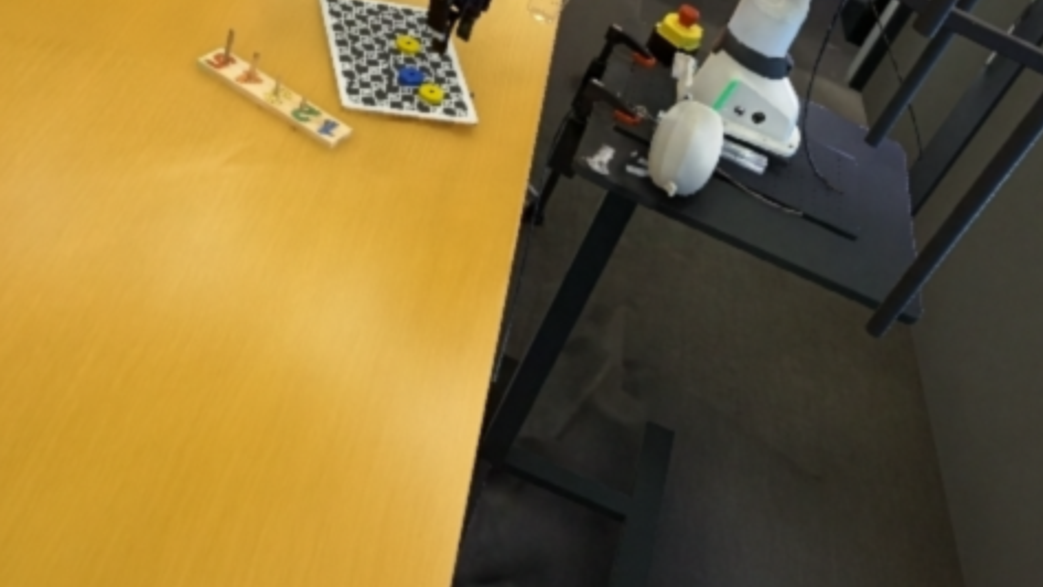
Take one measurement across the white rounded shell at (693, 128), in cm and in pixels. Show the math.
True size ≈ 9.7 cm
Edges: (661, 120), (722, 137)
Size in the image = √((722 − 661)² + (137 − 120)²) = 63 px
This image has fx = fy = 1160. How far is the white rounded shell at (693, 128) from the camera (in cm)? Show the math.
Distance from the camera = focal length × true size ÷ size in the image = 1160 × 9.7 ÷ 63 = 178.6 cm
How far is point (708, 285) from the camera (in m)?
3.571
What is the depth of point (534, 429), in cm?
281.2
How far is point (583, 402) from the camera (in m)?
2.953
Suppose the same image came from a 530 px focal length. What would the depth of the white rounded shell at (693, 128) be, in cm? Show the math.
Distance from the camera = focal length × true size ÷ size in the image = 530 × 9.7 ÷ 63 = 81.6 cm
